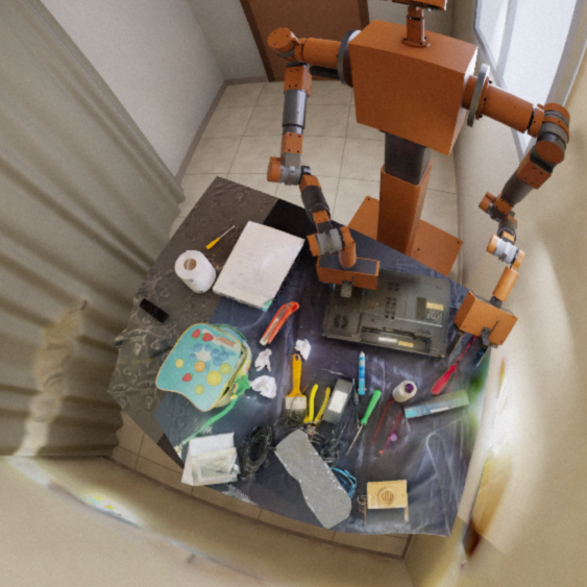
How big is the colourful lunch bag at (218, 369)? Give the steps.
True span ≈ 25.4 cm
Edges: (174, 346), (250, 387)
Apparent span = √((250 − 174)² + (387 − 346)²) = 86 px
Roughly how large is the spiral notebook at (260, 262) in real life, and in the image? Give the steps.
True span ≈ 28.1 cm
Edges: (240, 302), (278, 230)
Apparent span = √((278 − 240)² + (302 − 230)²) = 81 px
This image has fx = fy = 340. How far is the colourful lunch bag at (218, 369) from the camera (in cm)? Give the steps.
Distance = focal length × true span ÷ apparent span = 340 × 25.4 ÷ 86 = 100.4 cm
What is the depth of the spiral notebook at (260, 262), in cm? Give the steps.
Distance = focal length × true span ÷ apparent span = 340 × 28.1 ÷ 81 = 118.0 cm
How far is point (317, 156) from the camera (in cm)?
211.1
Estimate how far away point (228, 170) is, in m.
2.302
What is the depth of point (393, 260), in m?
1.012
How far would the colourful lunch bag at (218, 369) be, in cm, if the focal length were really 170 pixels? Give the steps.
Distance = focal length × true span ÷ apparent span = 170 × 25.4 ÷ 86 = 50.2 cm
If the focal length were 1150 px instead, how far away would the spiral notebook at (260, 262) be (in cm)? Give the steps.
Distance = focal length × true span ÷ apparent span = 1150 × 28.1 ÷ 81 = 399.0 cm
